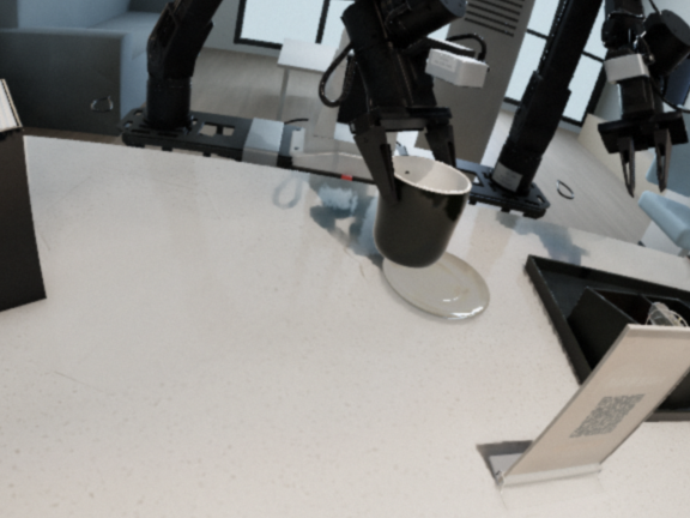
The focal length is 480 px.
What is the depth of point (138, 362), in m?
0.332
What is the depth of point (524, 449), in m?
0.325
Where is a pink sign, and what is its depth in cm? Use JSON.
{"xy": [654, 361], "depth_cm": 22.5}
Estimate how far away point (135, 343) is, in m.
0.346
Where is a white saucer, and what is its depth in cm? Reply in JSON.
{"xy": [470, 294], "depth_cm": 46.5}
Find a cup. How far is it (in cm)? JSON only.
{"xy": [431, 209], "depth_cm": 41.9}
